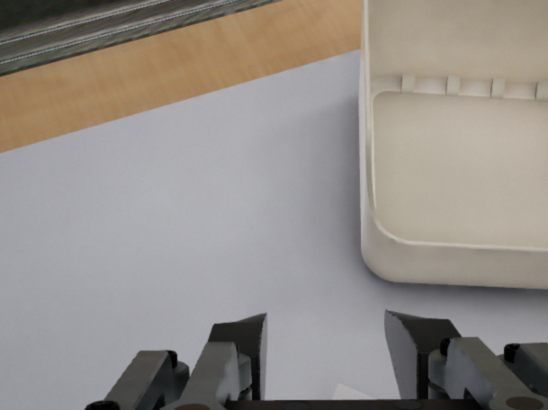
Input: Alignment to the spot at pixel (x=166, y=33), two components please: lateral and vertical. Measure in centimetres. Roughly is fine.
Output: left: 9 and up: 11
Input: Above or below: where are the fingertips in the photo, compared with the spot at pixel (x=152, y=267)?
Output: below
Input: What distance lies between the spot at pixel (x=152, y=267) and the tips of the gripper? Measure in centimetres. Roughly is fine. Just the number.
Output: 17
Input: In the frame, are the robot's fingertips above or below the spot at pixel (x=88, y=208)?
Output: below
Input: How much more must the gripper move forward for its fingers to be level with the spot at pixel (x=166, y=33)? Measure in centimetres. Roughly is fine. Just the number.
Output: 28
